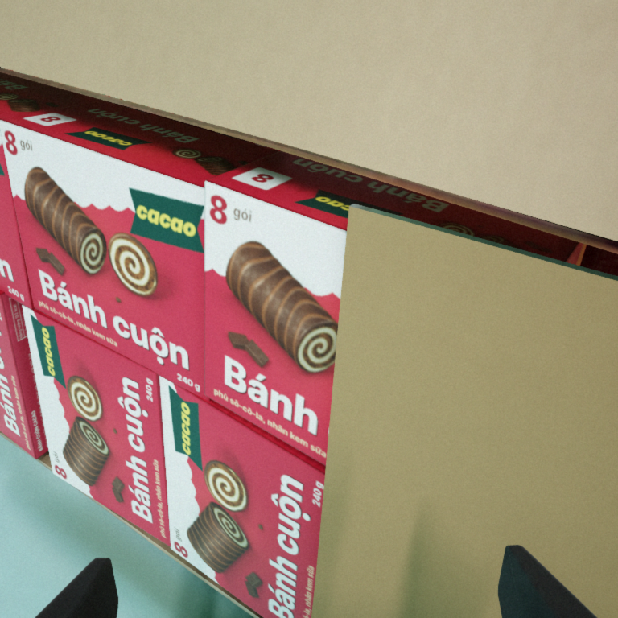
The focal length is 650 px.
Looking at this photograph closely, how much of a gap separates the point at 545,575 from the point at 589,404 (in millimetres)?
72

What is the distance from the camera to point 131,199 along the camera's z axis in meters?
0.26

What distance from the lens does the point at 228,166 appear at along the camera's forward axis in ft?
0.84

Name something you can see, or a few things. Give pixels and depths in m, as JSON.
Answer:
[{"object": "snack box", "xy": [102, 413], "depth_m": 0.336}]

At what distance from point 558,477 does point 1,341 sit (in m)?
0.30

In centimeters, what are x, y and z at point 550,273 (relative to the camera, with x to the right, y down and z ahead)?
(6.2, -0.9, 16.8)

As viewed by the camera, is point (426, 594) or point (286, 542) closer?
point (426, 594)

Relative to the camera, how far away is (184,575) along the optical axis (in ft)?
1.52

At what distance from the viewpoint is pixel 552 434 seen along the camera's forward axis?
18.6 centimetres

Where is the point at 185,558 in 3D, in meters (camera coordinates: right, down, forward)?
(-0.067, 0.134, 0.353)

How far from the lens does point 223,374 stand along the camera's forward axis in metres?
0.27

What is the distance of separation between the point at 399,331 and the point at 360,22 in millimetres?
92

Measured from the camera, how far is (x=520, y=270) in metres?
0.17

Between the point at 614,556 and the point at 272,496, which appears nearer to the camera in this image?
the point at 614,556

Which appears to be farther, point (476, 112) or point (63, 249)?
point (63, 249)

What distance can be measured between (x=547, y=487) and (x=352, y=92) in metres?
0.13

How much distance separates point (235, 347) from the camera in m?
0.25

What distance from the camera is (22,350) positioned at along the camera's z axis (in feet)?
1.21
